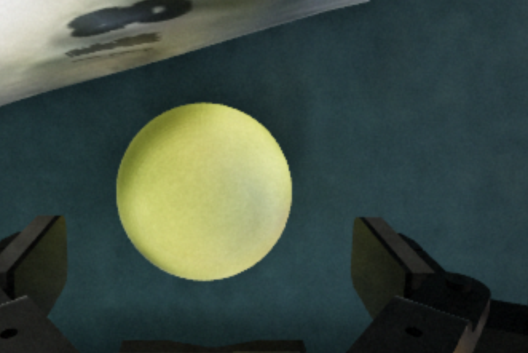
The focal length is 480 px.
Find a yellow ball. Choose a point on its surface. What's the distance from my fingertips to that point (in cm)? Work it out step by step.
Where the fingertips would meet: at (210, 238), depth ≈ 14.7 cm
Yellow ball: at (203, 178), depth ≈ 15.2 cm
Forward = object depth − fingertip depth = 15.2 − 14.7 = 0.5 cm
Right of the fingertips ≈ -0.2 cm
Down from the fingertips ≈ -1.8 cm
Distance = √(forward² + right² + down²) = √(0.5² + (-0.2)² + (-1.8)²) = 1.9 cm
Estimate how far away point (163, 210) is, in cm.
15.3
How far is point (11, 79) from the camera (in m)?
0.173
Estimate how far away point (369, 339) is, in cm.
7.1
